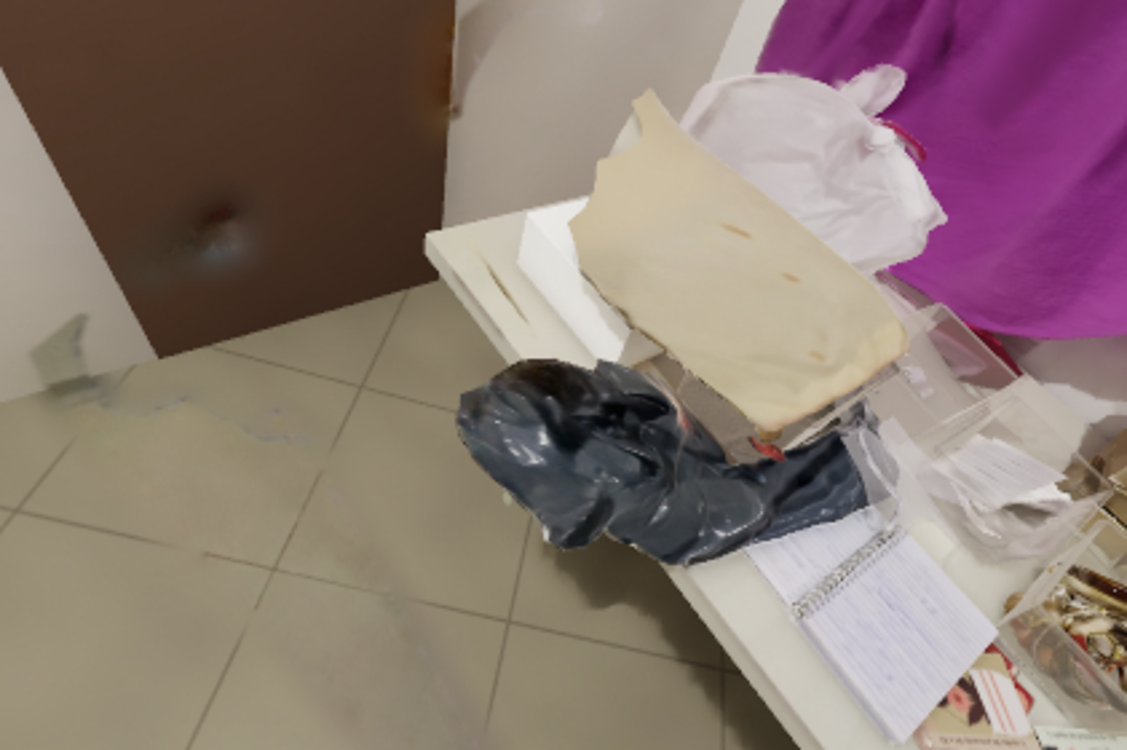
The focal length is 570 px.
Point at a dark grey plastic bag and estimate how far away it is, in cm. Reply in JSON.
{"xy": [622, 483], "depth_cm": 37.5}
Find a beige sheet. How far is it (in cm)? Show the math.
Position in the image: (774, 298)
Opposite edges: (656, 342), (786, 212)
Size in pixels = √((786 - 656)² + (342 - 212)²) = 184 px
True size ≈ 13.1 cm
Distance from the camera = focal length · true size / size in pixels = 570 · 13.1 / 184 = 40.6 cm
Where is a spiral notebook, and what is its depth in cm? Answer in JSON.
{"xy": [874, 638], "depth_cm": 42.4}
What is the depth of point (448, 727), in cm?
99.6
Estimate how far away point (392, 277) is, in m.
1.454
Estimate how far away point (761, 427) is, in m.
0.364
